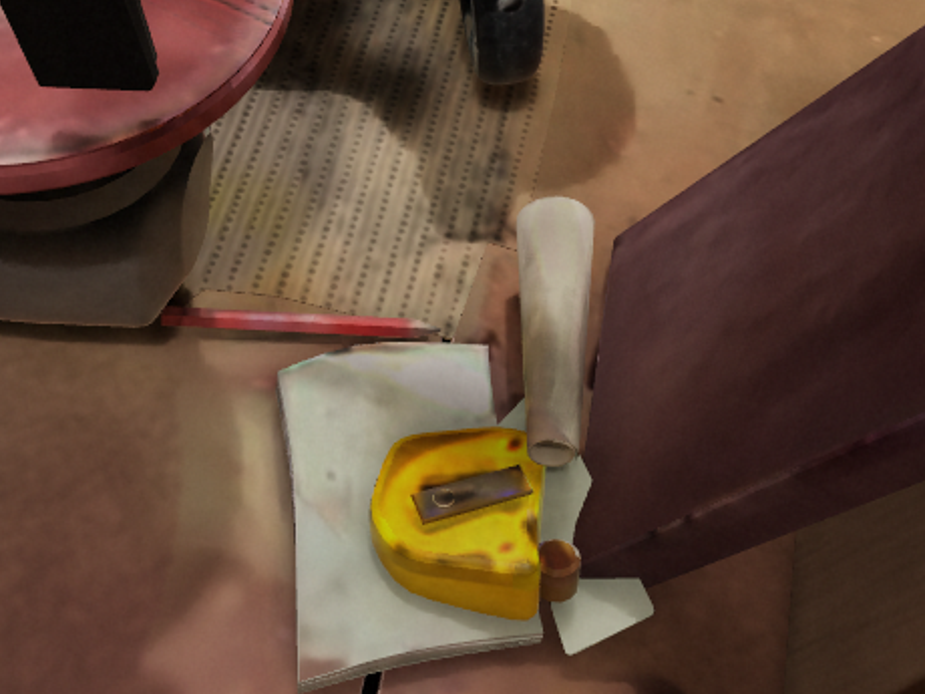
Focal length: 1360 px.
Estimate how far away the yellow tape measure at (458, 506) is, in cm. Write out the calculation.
Physical span ≈ 6.3 cm
Edges: (429, 432), (502, 617)
Span in the image = √((502 - 429)² + (617 - 432)²) = 199 px
Distance = focal length × physical span / span in the image = 1360 × 6.3 / 199 = 43.1 cm
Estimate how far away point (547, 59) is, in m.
0.567
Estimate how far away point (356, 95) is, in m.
0.548
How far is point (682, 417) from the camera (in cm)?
40.4
